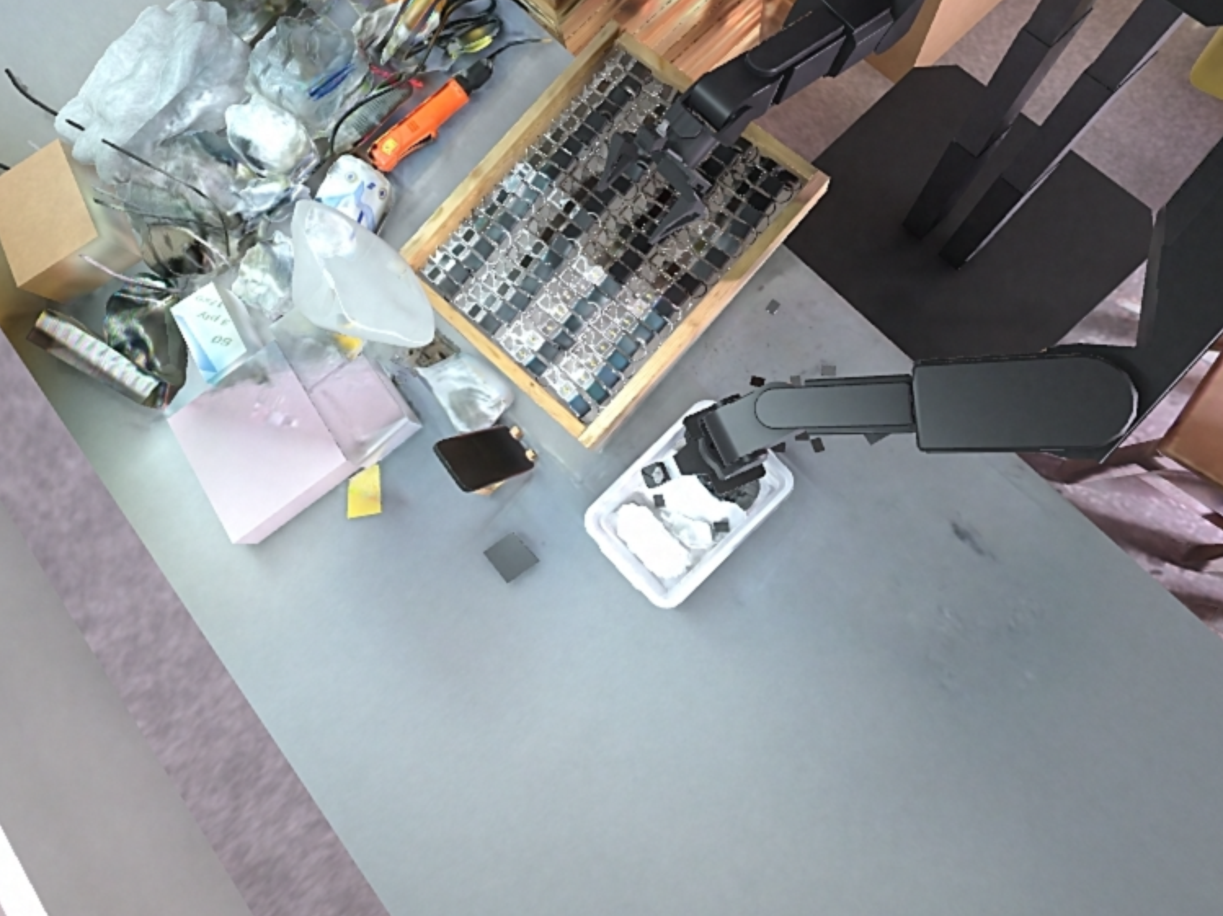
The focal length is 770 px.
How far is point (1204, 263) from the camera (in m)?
0.612
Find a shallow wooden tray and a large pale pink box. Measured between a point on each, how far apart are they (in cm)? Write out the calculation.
Shallow wooden tray: at (502, 358), depth ≈ 104.0 cm
Large pale pink box: at (291, 446), depth ≈ 109.4 cm
Gap across the image ≈ 32.9 cm
Depth gap = 109.4 - 104.0 = 5.4 cm
Total distance = √(gap across the image² + depth gap²) = √(32.9² + 5.4²) = 33.3 cm
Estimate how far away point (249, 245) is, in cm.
123.0
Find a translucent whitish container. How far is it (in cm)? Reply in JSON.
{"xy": [338, 266], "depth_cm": 103.5}
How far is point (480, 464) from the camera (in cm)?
98.8
